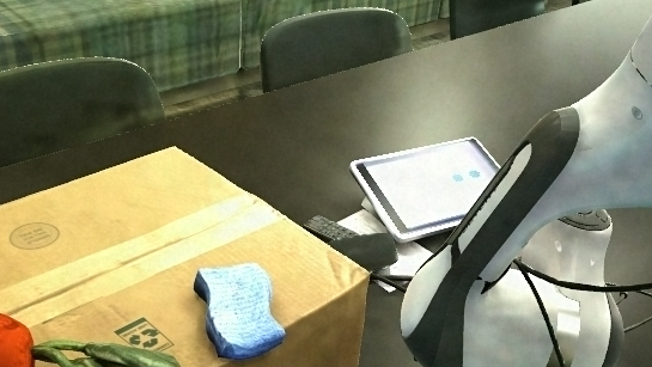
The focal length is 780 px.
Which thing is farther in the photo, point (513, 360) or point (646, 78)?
point (513, 360)

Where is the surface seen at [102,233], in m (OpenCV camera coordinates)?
(-0.241, 0.054, 0.855)

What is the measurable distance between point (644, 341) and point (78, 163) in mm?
1032

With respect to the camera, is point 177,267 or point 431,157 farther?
point 431,157

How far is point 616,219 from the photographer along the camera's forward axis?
1448 millimetres

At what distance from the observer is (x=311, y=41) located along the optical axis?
2011 millimetres

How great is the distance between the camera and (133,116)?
170.0 cm

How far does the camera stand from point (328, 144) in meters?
1.616

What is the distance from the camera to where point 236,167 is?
150.7 cm

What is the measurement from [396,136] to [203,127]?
406mm

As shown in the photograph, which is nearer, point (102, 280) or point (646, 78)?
point (646, 78)

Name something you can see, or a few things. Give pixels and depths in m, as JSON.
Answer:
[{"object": "blue sponge", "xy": [227, 292], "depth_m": 0.750}, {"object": "white tablet", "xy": [408, 203], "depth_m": 1.341}]

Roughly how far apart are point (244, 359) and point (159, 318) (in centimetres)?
9.3

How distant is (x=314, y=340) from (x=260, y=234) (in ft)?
0.460

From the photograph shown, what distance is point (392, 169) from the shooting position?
4.595ft

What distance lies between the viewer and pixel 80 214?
0.883 meters

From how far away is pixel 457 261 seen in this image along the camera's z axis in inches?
23.42

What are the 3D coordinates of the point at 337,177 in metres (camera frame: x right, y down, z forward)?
(0.023, -0.012, 1.504)
